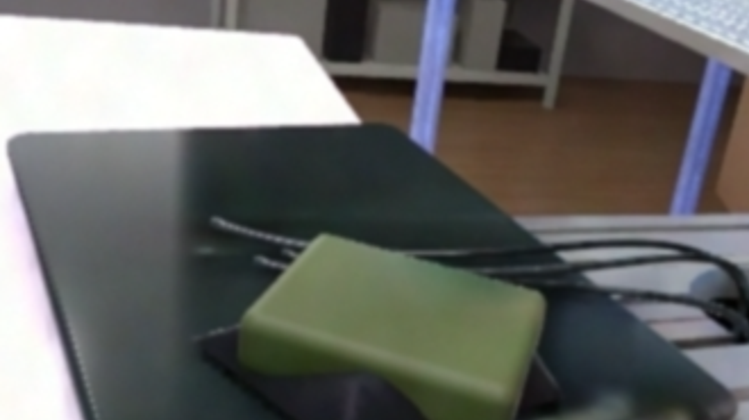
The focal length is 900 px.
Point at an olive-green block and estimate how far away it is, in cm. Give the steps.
Location: (427, 337)
Edges: (243, 319), (549, 402)
Apparent size = sqrt((549 - 243)^2 + (402 - 319)^2) = 317 px
Real size ≈ 11.2 cm
Depth = focal length * real size / apparent size = 900 * 11.2 / 317 = 31.8 cm
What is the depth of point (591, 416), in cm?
33.4
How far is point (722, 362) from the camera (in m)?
0.41
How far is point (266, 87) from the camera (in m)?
0.73
